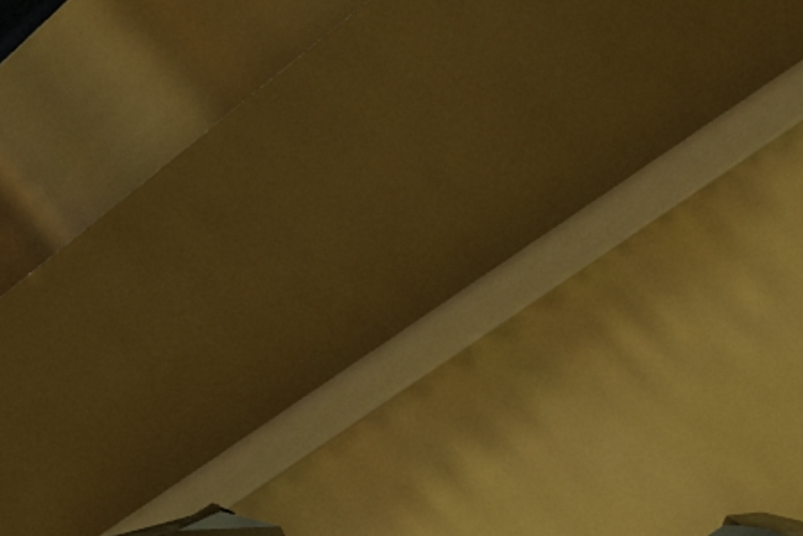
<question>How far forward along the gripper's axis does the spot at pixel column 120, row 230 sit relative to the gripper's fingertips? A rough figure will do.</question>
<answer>0.10 m</answer>
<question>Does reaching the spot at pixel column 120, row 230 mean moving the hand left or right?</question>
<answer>left</answer>
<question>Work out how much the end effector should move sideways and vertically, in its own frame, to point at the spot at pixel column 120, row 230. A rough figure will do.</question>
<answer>0.06 m to the left, 0.04 m down</answer>
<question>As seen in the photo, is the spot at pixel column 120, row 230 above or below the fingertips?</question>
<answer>above</answer>
